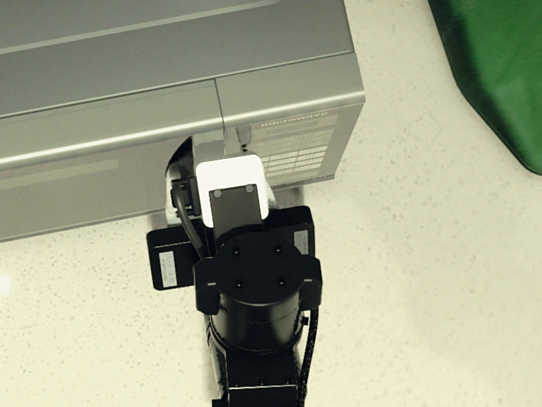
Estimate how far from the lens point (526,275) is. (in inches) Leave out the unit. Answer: 55.5
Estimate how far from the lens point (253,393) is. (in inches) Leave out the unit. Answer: 40.8
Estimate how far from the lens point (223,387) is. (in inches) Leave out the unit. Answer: 42.1
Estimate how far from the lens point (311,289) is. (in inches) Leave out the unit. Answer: 40.3
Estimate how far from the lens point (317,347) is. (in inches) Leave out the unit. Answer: 54.7
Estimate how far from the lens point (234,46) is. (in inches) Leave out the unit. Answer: 44.7
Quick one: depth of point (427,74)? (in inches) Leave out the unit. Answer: 56.6
